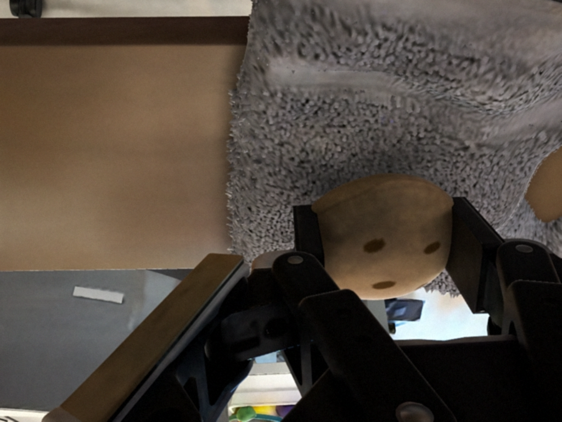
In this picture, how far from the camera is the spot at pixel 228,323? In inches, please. roughly 4.6 in
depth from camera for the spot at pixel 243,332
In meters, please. roughly 0.121 m
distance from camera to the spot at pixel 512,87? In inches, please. roughly 6.1 in
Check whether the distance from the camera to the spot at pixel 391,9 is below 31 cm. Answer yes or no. yes
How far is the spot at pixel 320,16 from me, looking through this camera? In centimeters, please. roughly 13.1 cm
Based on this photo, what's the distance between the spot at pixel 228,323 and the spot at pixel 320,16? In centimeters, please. roughly 8.1 cm
